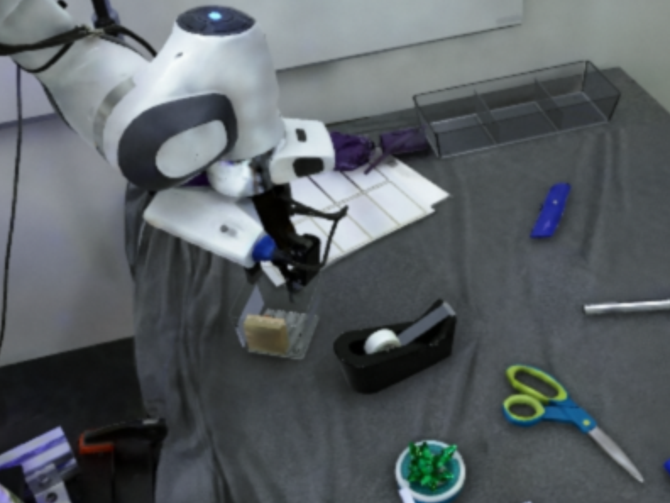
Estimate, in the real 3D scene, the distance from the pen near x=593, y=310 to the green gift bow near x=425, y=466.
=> around 344 millimeters
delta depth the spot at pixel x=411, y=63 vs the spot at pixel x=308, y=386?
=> around 400 millimeters
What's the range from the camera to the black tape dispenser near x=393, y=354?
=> around 1025 millimeters
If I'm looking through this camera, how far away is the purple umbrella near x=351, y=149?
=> around 1372 millimeters
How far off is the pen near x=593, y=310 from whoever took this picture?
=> around 1103 millimeters
